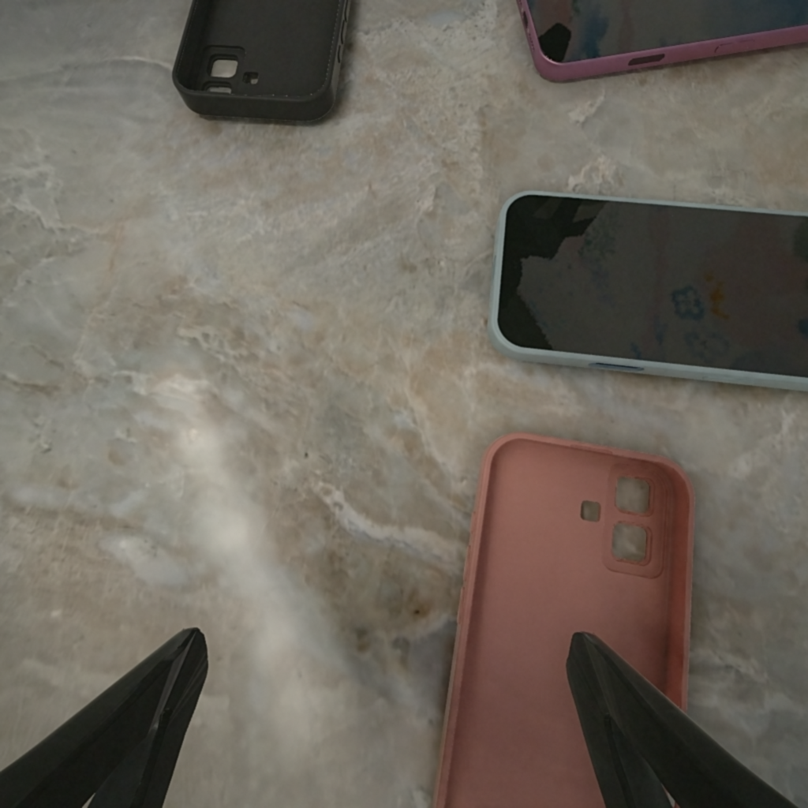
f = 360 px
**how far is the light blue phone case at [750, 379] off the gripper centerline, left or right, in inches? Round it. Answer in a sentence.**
Relative to the jaws, the side-to-side position of the light blue phone case at [750, 379] is 5 inches right.

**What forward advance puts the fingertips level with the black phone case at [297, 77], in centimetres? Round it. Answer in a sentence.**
Counting only the direction the gripper points, the black phone case at [297, 77] is ahead of the jaw tips by 16 centimetres.

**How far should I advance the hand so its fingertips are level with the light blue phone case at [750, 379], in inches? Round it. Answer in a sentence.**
Counting only the direction the gripper points, the light blue phone case at [750, 379] is ahead of the jaw tips by 3 inches.

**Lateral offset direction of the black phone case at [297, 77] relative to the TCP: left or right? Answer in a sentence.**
Measured against the claw, the black phone case at [297, 77] lies left.

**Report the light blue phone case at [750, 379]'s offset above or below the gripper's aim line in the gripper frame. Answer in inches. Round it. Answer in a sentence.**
For the arm to point straight at the light blue phone case at [750, 379], its up/down shift in the gripper frame is 2 inches up.

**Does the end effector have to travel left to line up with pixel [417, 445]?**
No.

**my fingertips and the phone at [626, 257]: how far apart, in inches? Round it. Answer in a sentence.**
The separation between the fingertips and the phone at [626, 257] measures 6 inches.

